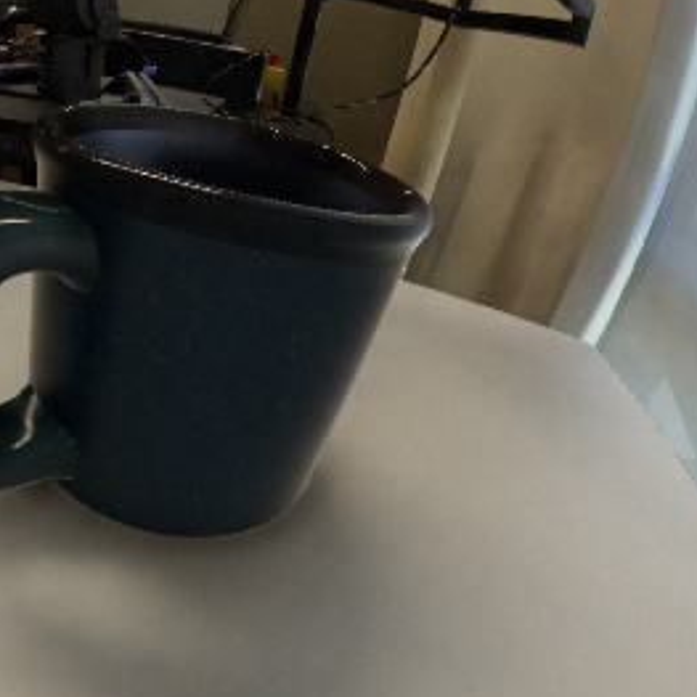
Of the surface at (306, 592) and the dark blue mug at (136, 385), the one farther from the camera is the surface at (306, 592).
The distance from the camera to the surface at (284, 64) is one hundred sixty-three centimetres.
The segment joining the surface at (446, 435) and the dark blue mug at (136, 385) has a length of fifteen centimetres.
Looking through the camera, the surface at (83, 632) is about eleven centimetres away.
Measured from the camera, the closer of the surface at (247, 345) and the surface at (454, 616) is the surface at (247, 345).
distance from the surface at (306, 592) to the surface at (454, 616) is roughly five centimetres
